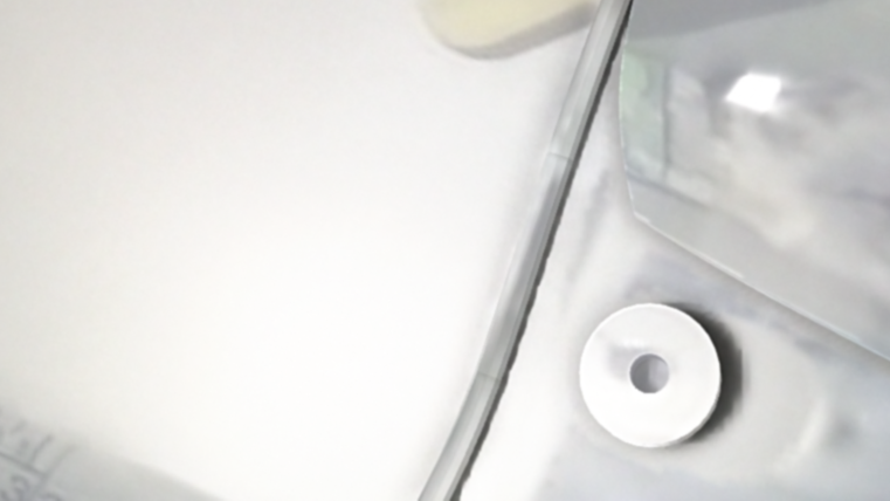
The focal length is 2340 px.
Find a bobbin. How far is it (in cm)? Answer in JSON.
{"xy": [663, 398], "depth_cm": 35.0}
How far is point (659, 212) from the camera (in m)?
0.36
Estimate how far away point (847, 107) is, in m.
0.35
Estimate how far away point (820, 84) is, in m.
0.35
